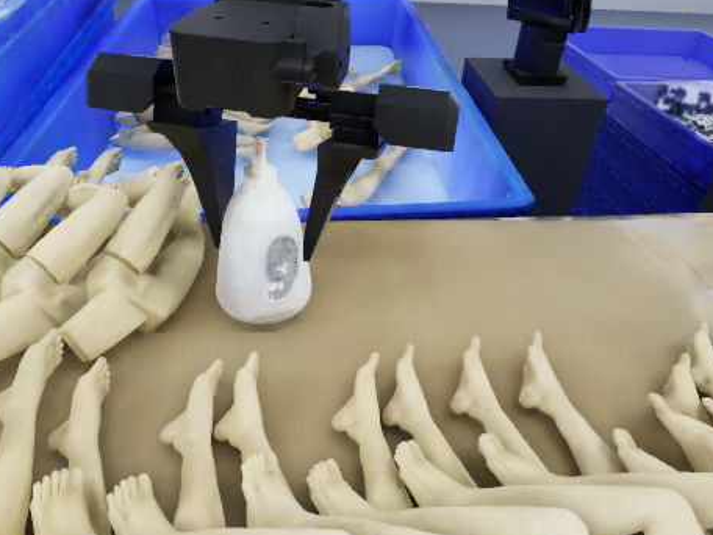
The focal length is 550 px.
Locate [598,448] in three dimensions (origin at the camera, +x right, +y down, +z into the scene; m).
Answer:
(0.108, 0.079, 0.257)

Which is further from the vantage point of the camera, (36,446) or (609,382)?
(609,382)

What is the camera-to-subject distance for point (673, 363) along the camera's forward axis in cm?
32.1

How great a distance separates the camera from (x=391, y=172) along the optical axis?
64.8 centimetres

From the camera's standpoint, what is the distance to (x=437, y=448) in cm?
25.4

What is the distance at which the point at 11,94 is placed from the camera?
0.545 meters

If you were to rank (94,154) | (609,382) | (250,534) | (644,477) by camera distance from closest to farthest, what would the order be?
1. (250,534)
2. (644,477)
3. (609,382)
4. (94,154)

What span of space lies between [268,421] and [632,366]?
203 millimetres

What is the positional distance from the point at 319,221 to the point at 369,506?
0.137 m

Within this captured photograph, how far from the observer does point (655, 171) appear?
132.6 centimetres

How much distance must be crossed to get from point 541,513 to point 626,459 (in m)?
0.074

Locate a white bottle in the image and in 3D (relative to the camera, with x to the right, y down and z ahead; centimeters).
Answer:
[257,290], at (-5.3, 1.1, 29.5)

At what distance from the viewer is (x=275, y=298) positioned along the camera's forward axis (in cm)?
30.0

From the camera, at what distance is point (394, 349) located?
1.036 ft

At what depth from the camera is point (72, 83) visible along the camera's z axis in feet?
2.003

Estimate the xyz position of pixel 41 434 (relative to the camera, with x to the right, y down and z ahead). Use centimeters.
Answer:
(-14.5, 7.5, 26.3)

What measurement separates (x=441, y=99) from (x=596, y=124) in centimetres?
49.4

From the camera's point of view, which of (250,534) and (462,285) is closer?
(250,534)
